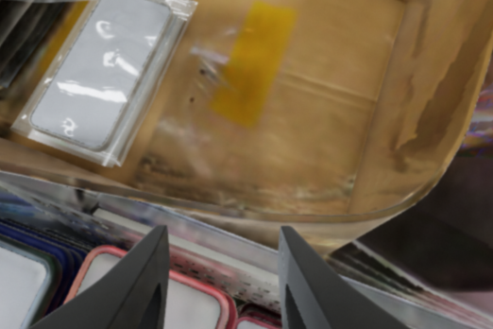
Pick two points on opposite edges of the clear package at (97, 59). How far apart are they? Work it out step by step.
True span: about 9.3 cm
Endpoints: (63, 43), (152, 86)
Apparent span = sqrt((152 - 63)^2 + (86 - 43)^2) = 99 px
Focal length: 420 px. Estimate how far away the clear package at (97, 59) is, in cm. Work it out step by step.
Distance = focal length * true span / apparent span = 420 * 9.3 / 99 = 39.5 cm
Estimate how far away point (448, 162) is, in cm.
24.3
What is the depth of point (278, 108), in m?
0.388
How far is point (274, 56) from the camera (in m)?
0.410
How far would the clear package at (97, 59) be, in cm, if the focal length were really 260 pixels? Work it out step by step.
Distance = focal length * true span / apparent span = 260 * 9.3 / 99 = 24.4 cm
